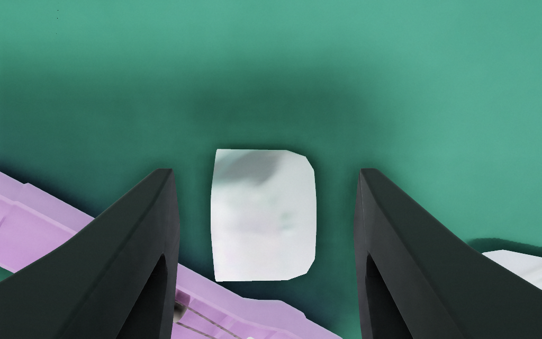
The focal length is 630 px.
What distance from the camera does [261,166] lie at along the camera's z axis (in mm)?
103

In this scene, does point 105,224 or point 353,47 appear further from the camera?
point 353,47

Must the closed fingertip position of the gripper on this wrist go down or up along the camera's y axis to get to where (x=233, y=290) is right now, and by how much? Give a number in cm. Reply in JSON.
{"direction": "down", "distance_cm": 2.1}

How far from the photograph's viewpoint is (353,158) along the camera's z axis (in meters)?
0.113

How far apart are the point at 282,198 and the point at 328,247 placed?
0.033 m

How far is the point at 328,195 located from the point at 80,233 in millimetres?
54

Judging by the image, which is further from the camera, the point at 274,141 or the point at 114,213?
the point at 274,141

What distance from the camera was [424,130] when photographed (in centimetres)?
10.9

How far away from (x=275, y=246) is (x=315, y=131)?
0.023 m

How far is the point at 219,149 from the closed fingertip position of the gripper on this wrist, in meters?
0.012

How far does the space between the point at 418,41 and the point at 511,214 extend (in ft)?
0.139

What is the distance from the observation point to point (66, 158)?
0.114 m

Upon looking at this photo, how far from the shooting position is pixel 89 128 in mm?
110

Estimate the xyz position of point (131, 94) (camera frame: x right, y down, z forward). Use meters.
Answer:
(-0.023, -0.013, 0.106)

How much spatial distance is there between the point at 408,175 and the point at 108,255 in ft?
0.208

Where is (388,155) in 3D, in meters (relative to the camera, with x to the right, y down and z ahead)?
(0.021, -0.002, 0.113)

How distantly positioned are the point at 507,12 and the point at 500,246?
0.050 m

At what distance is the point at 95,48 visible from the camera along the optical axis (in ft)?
0.330

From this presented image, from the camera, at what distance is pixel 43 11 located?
3.81 inches

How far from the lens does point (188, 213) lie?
122mm

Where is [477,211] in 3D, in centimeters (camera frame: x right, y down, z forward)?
(3.9, 0.8, 12.0)

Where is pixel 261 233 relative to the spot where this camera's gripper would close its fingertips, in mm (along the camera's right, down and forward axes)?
(-1, 5, -11)

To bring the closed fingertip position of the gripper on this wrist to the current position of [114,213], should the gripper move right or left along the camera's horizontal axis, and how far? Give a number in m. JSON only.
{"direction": "left", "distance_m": 0.020}

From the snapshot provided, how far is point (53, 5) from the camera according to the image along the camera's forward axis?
0.096 metres
